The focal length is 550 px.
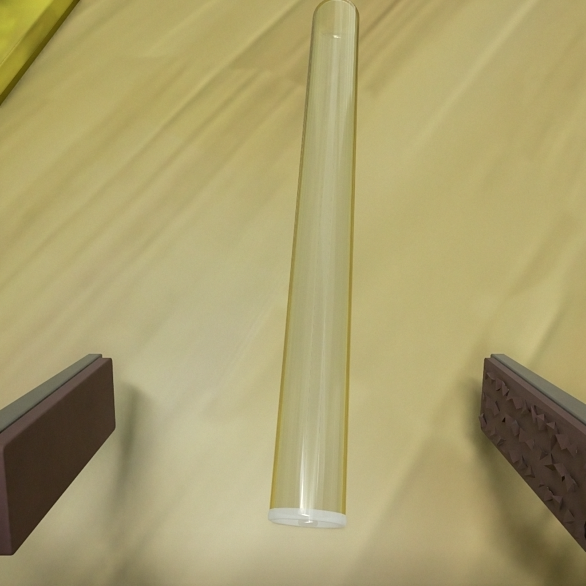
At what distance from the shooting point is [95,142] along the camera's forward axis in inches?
8.48

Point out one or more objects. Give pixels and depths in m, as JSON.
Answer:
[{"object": "clear test tube", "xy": [311, 438], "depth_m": 0.139}]

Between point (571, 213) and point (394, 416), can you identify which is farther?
point (571, 213)

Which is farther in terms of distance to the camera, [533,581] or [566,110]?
[566,110]

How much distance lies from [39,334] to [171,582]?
0.285ft

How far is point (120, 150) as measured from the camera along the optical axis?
0.699 feet

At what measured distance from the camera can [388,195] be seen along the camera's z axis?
0.197 meters

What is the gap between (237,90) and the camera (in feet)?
0.739

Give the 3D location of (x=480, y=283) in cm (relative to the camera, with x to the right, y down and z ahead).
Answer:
(6.1, -0.3, 17.9)

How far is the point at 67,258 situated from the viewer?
0.627 ft

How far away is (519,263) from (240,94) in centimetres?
12.7

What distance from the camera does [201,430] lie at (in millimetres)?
161

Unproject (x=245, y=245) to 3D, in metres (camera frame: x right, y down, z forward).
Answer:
(-0.016, -0.016, 0.190)

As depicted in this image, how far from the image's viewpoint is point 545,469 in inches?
4.16

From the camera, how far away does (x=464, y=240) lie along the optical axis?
18.7 cm

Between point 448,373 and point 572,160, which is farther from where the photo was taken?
point 572,160

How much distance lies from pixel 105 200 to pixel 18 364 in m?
0.066

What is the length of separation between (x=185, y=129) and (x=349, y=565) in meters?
0.164
